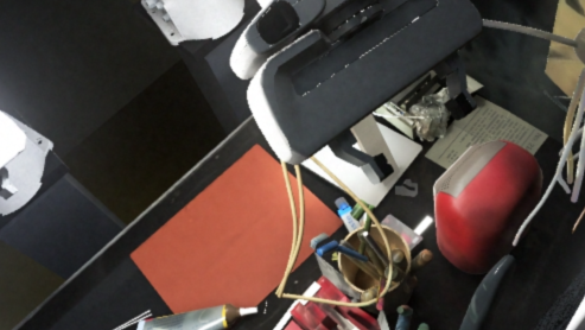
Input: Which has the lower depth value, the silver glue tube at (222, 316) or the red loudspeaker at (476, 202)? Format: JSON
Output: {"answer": "red loudspeaker"}
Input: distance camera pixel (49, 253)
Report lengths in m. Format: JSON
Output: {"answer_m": 1.108}
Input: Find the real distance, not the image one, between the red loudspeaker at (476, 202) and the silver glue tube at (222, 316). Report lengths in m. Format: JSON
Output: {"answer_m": 0.372}
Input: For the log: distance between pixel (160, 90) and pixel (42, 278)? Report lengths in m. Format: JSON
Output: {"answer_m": 0.728}
